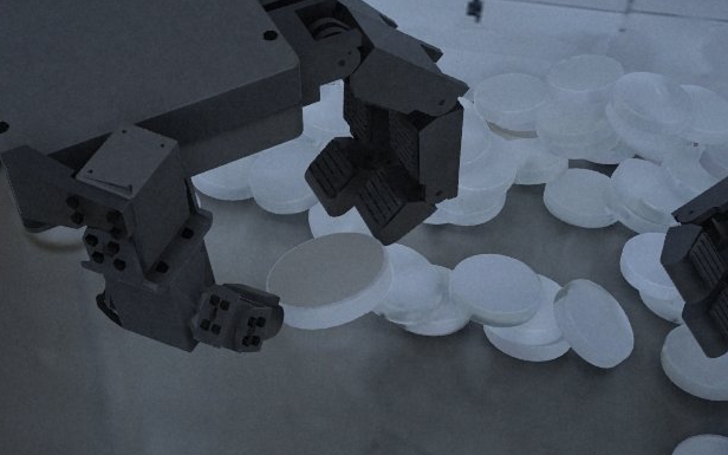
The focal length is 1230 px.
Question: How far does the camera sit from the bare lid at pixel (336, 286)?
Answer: 19.2 in

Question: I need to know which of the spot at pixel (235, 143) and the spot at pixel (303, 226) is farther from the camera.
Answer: the spot at pixel (303, 226)

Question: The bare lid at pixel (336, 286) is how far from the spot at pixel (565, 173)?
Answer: 14.2 in

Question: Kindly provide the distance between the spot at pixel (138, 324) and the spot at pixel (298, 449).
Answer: 8.8 in

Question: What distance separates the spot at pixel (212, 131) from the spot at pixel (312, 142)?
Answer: 15.8 in

